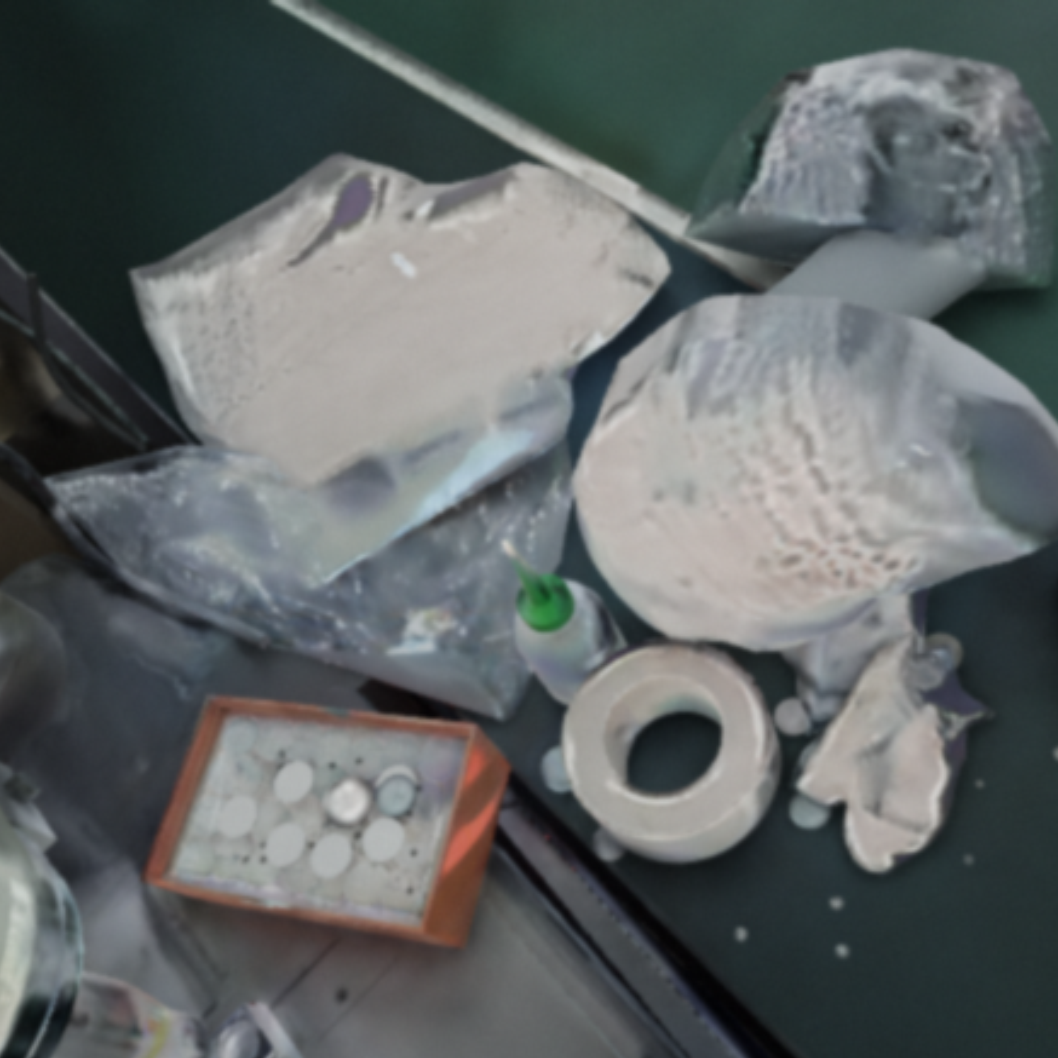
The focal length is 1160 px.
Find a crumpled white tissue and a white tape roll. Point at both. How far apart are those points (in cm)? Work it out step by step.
Crumpled white tissue: pixel (880, 754), depth ≈ 69.0 cm
White tape roll: pixel (637, 696), depth ≈ 72.9 cm
Offset across the image ≈ 14.6 cm
Depth offset = 72.9 − 69.0 = 3.9 cm
Distance = √(offset across the image² + depth offset²) = √(14.6² + 3.9²) = 15.1 cm
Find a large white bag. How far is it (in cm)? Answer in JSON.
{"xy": [768, 502], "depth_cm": 62.0}
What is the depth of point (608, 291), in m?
0.89
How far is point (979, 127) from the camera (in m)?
0.76
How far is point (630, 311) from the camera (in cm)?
88.2
